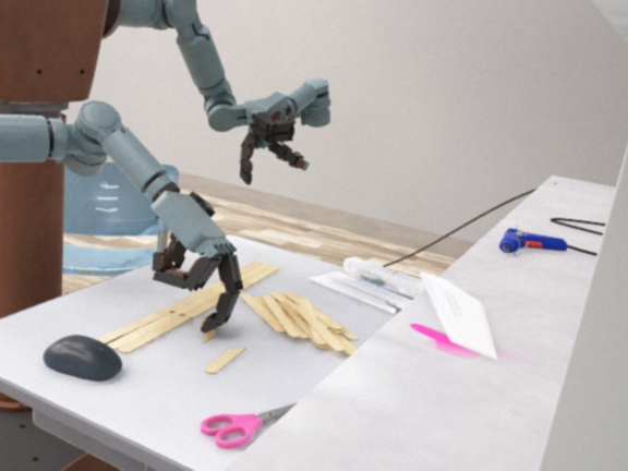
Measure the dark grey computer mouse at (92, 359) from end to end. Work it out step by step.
Real size ≈ 9.5 cm
Edge pixels: (48, 347), (121, 368)
Size in the image = √((121 − 48)² + (368 − 347)²) = 76 px
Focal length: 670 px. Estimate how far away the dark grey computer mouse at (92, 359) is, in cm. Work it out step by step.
Depth = focal length × real size ÷ size in the image = 670 × 9.5 ÷ 76 = 83.8 cm
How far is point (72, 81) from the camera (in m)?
1.202
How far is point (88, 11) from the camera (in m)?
1.193
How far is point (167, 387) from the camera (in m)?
0.811
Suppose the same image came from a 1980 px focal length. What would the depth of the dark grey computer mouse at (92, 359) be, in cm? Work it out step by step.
Depth = focal length × real size ÷ size in the image = 1980 × 9.5 ÷ 76 = 247.5 cm
